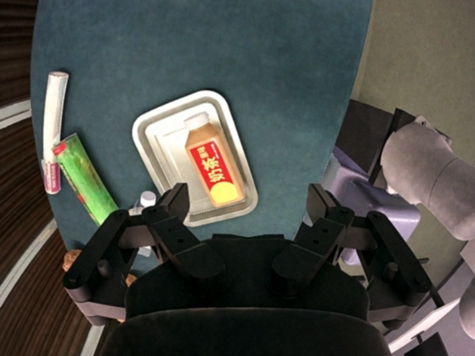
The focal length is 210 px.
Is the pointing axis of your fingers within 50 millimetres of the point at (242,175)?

No.

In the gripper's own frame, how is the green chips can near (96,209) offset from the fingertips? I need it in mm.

Left 304 millimetres, down 128 millimetres, forward 167 millimetres.

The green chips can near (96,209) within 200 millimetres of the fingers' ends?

No.

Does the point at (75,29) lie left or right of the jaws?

Left.

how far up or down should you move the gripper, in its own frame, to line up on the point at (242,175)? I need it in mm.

Down 71 millimetres.

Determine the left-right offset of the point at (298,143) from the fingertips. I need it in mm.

Right 91 millimetres.

